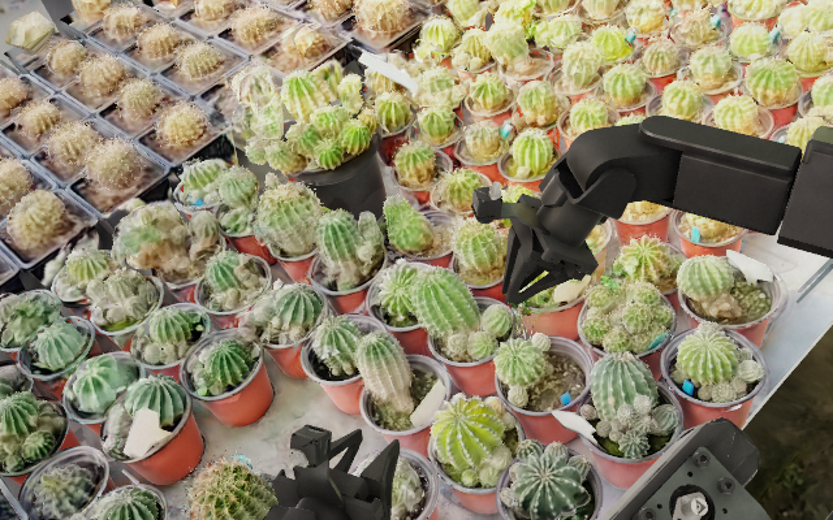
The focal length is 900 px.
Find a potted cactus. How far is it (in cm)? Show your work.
Location: (318, 133)
Opposite edges: (246, 142), (378, 148)
Apparent span = sqrt((378 - 246)^2 + (148 - 142)^2) = 132 px
True span: about 19.7 cm
Depth = focal length * true span / apparent span = 900 * 19.7 / 132 = 134.3 cm
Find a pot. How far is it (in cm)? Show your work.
Location: (124, 371)
Opposite edges: (72, 419), (127, 352)
Apparent span = sqrt((127 - 72)^2 + (419 - 352)^2) = 87 px
True span: about 11.6 cm
Depth = focal length * true span / apparent span = 900 * 11.6 / 87 = 120.0 cm
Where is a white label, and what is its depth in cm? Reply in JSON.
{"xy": [570, 424], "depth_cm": 101.0}
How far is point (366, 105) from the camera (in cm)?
157.1
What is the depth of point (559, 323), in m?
1.175
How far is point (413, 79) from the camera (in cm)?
158.4
